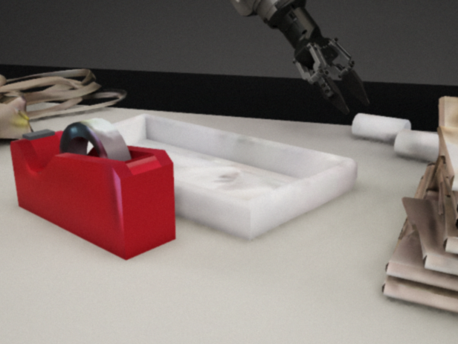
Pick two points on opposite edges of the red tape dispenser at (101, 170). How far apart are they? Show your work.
True size: about 10.9 cm
Endpoints: (71, 232), (120, 134)
Size in the image = sqrt((120 - 71)^2 + (232 - 134)^2) = 110 px
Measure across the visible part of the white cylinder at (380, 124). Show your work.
True size: about 3.6 cm
Endpoints: (379, 140), (382, 116)
Size in the image = sqrt((382 - 379)^2 + (140 - 116)^2) = 24 px
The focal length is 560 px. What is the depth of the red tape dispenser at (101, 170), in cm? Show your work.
Distance from the camera = focal length * true size / size in the image = 560 * 10.9 / 110 = 55.5 cm
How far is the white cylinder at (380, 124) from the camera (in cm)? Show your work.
Distance from the camera = focal length * true size / size in the image = 560 * 3.6 / 24 = 84.0 cm
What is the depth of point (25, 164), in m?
0.58
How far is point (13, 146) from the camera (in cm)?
58.4
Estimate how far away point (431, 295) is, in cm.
41.3
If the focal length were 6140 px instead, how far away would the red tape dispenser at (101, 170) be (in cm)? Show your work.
Distance from the camera = focal length * true size / size in the image = 6140 * 10.9 / 110 = 608.4 cm
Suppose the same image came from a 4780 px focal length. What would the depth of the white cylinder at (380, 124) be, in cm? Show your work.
Distance from the camera = focal length * true size / size in the image = 4780 * 3.6 / 24 = 717.0 cm
